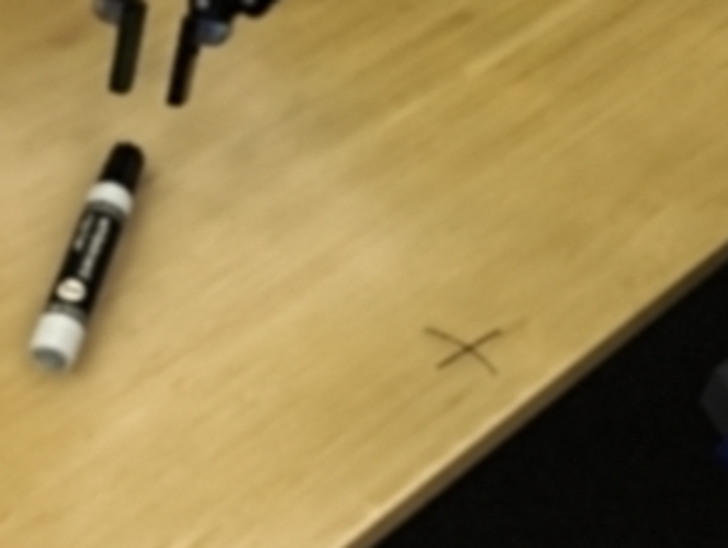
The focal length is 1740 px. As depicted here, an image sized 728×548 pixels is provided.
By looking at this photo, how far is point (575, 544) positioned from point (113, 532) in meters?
0.877

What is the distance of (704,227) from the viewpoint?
81.1cm

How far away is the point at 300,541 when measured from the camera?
0.688m

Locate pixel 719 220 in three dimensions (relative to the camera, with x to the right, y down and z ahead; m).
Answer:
(0.167, -0.025, 0.814)

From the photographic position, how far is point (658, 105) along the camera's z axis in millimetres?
853

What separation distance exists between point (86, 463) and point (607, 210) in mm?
271

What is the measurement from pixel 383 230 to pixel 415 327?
0.177ft

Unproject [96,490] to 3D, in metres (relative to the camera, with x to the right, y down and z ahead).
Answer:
(-0.105, 0.085, 0.691)

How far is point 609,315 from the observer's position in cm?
77.3

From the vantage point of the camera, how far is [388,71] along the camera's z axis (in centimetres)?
84.4

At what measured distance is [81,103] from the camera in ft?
2.651

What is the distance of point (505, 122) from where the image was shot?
2.736ft

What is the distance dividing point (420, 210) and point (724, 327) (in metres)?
0.927

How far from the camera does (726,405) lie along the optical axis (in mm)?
736

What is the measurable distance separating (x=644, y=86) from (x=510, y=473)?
72.8 cm

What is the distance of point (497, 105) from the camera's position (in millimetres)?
840

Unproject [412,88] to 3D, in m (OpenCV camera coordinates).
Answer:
(0.024, -0.089, 0.839)
